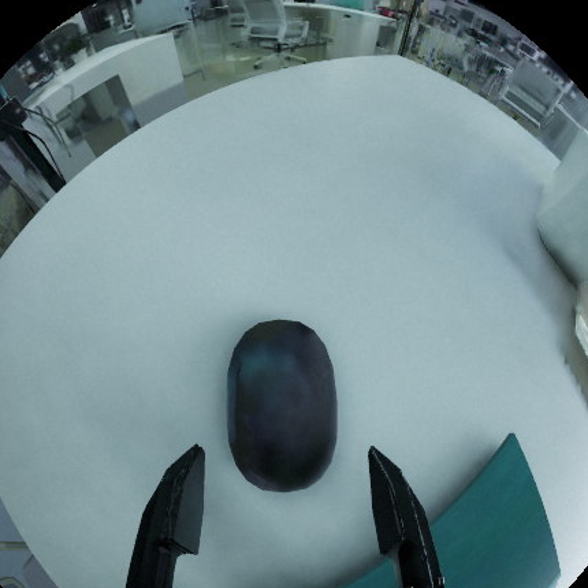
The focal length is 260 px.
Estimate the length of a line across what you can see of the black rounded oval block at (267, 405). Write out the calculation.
Actual size: about 6.1 cm
Edge pixels: (225, 405), (337, 405)
Size in the image = 337 - 225 = 112 px
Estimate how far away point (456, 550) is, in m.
0.107
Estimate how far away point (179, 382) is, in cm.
16.3
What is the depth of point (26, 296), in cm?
18.3
